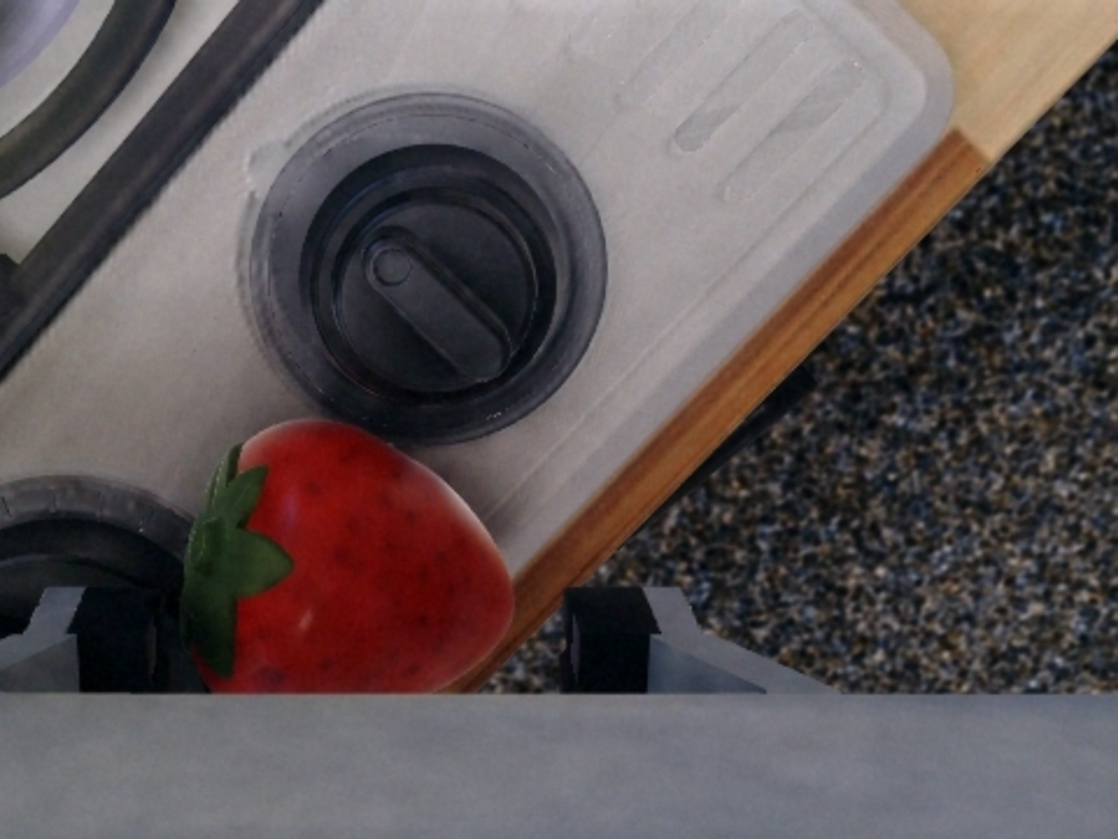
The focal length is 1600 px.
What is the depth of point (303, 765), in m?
0.14
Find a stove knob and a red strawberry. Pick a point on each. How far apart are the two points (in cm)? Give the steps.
Stove knob: pixel (427, 301), depth ≈ 20.0 cm
Red strawberry: pixel (422, 604), depth ≈ 20.0 cm
Difference across the image ≈ 3.8 cm
Depth difference = 20.0 - 20.0 = 0.0 cm
Total distance = √(difference across the image² + depth difference²) = √(3.8² + 0.0²) = 3.8 cm
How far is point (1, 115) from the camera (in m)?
0.21
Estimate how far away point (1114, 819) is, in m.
0.13
